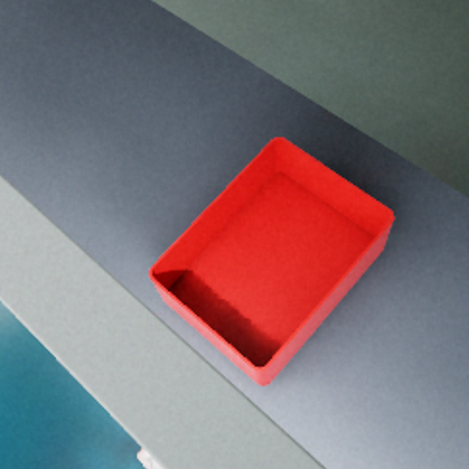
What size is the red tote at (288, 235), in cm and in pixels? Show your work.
True size ≈ 31.6 cm
Edge pixels: (202, 334), (341, 175)
Size in pixels = √((341 − 202)² + (334 − 175)²) = 211 px
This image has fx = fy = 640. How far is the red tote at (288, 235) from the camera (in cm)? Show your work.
Depth = focal length × true size ÷ size in pixels = 640 × 31.6 ÷ 211 = 95.8 cm
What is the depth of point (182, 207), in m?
1.093
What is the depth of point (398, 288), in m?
0.974
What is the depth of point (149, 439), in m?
0.477
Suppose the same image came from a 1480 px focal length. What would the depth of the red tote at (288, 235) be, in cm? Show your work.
Depth = focal length × true size ÷ size in pixels = 1480 × 31.6 ÷ 211 = 221.6 cm
